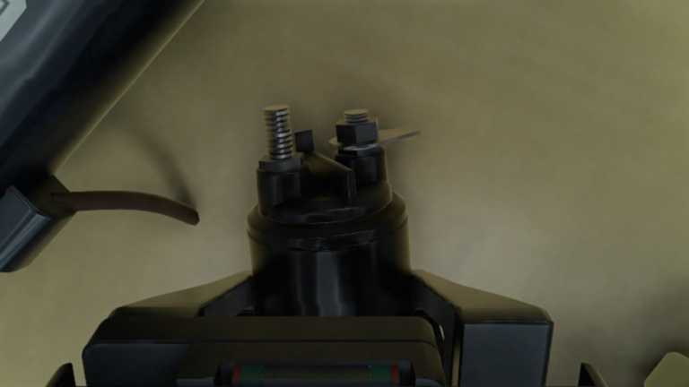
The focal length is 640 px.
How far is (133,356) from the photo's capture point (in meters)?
0.121

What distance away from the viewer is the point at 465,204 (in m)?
0.221

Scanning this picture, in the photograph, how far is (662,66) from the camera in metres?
0.204

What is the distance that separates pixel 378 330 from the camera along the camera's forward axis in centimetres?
12.4

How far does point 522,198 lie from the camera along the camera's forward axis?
220 millimetres

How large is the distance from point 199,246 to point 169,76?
61 millimetres

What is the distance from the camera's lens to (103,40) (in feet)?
0.502

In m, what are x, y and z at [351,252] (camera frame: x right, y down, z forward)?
(0.002, 0.016, 0.175)

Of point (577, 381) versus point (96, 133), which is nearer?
point (96, 133)

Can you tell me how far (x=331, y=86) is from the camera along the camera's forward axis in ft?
0.684

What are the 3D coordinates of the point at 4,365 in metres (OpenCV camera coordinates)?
(-0.132, 0.067, 0.248)

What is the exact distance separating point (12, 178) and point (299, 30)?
0.308 feet

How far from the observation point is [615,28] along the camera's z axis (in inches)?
7.88

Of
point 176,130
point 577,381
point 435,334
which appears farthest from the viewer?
point 577,381

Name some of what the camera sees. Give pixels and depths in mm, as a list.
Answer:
- black solenoid (344, 226): 175 mm

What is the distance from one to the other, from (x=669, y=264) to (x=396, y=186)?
102 mm

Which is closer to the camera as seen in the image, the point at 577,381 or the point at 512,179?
the point at 512,179

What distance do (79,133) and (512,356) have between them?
4.97 inches
